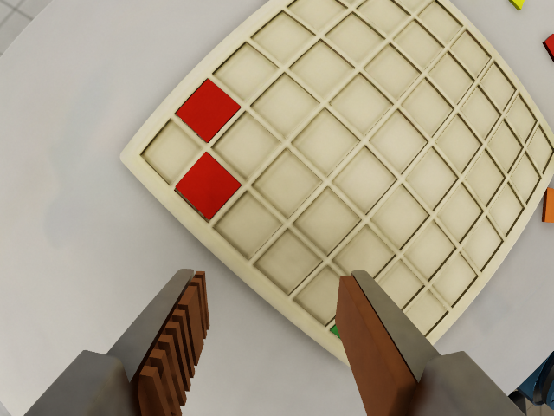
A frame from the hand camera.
- At what distance from the camera does pixel column 196, row 74 appear? Report lengths in centimeters.
= 13.9
- Camera distance of the red square tile located at column 206, row 122? Report lengths in centimeters.
= 13.9
- What is the depth value of pixel column 535, row 123? Report lengths in centimeters.
= 13.9
- 7 cm: is pixel column 343, row 91 farther than that from the camera?
= yes
- Quick one: depth of pixel column 549, row 359? Report lengths in centimeters.
= 25.6
